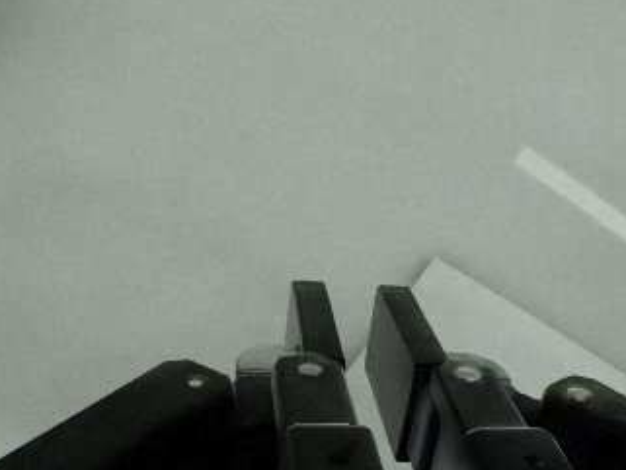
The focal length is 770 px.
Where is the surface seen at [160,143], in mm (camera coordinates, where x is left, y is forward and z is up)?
(49, 242, 30)

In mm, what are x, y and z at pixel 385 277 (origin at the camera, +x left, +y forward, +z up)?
(-25, 262, -15)

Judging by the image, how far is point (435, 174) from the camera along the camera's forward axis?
0.248 meters

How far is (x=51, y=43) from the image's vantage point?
227 millimetres

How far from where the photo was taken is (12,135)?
239 millimetres

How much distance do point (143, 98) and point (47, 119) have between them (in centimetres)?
3.3

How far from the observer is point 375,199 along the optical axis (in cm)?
25.1

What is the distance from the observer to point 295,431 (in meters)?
0.097

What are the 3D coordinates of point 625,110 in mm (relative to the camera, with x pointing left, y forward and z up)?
(-105, 241, 41)

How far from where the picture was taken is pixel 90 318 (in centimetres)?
26.6

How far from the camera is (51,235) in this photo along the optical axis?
253 mm

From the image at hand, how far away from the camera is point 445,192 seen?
0.822 feet

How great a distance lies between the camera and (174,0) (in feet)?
0.734
